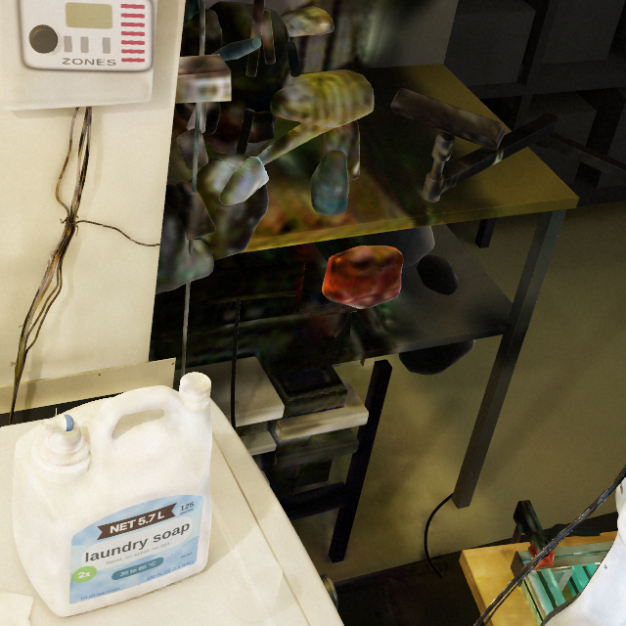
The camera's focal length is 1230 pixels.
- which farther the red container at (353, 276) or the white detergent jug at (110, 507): the red container
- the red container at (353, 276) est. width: 0.14 m
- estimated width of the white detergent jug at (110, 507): 0.24 m
